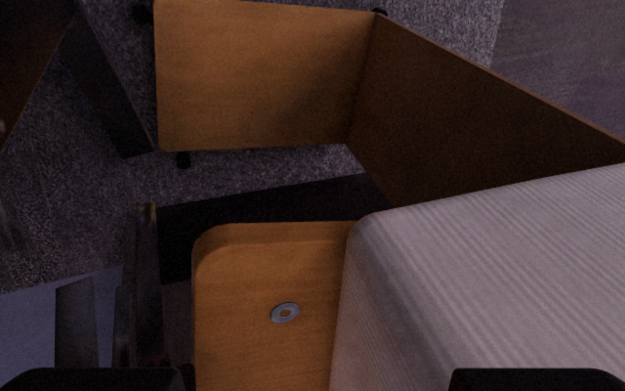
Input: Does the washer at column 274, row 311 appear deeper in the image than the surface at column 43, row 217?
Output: Nope.
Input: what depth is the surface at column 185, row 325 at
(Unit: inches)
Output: Roughly 27.8 in.
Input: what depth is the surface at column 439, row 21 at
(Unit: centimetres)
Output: Roughly 91.8 cm.
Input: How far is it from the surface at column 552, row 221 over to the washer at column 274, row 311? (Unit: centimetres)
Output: Roughly 17.3 cm.
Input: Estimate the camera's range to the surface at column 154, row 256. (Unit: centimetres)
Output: Roughly 31.7 cm.
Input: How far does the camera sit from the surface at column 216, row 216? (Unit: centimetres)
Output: Roughly 94.0 cm.
